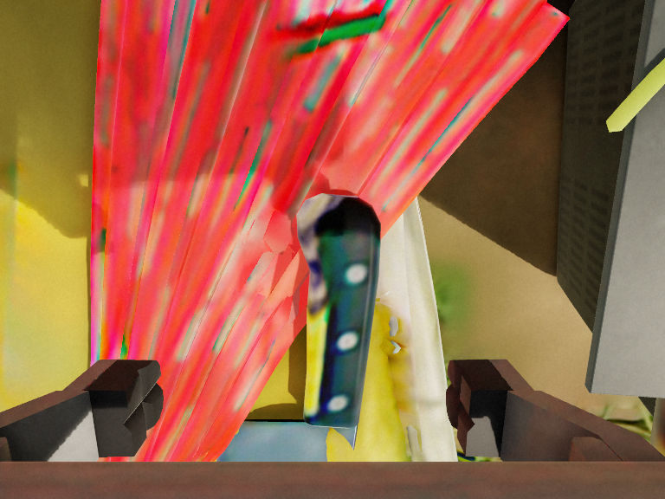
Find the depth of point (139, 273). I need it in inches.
About 6.0 in
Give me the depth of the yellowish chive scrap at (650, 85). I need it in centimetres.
About 17.0 cm
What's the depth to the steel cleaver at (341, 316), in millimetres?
About 164 mm
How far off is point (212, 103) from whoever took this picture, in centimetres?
About 14.1 cm
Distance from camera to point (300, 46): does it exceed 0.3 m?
No
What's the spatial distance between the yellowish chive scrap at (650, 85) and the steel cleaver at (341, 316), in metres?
About 0.168 m
